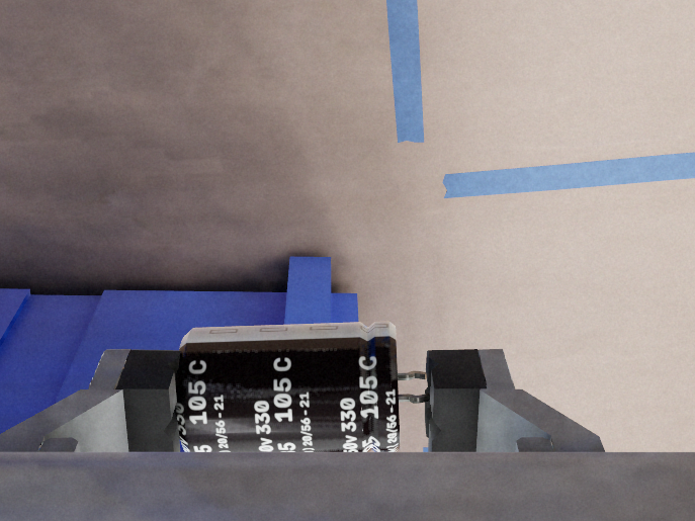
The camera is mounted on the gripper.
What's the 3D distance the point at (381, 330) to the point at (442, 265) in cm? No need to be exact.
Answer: 22 centimeters
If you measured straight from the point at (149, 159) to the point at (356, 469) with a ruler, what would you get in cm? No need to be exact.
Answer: 27 centimeters
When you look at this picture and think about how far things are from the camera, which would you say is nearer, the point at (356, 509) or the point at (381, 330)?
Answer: The point at (356, 509)
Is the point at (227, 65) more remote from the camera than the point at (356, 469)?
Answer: Yep
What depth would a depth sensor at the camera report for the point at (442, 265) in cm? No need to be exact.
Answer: 41 centimeters
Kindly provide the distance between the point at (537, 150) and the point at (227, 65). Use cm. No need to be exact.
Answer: 12 centimeters
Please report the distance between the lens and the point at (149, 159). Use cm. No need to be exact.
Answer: 39 centimeters
